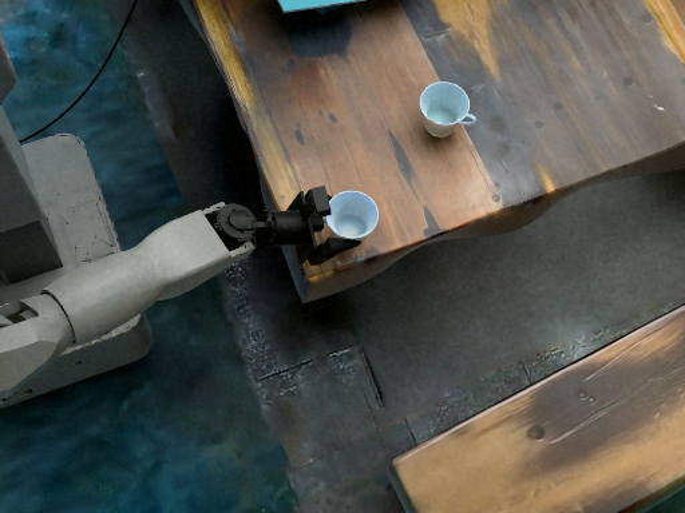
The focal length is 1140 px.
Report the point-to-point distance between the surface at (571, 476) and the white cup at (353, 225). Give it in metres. 0.65
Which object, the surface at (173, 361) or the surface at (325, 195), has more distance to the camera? surface at (173, 361)
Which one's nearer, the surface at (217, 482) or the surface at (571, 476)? surface at (571, 476)
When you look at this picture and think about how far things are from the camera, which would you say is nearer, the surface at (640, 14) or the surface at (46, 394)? surface at (640, 14)
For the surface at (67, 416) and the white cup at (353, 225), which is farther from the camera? surface at (67, 416)
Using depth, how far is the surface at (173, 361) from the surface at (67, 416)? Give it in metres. 0.26
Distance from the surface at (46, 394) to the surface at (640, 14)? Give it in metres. 1.50
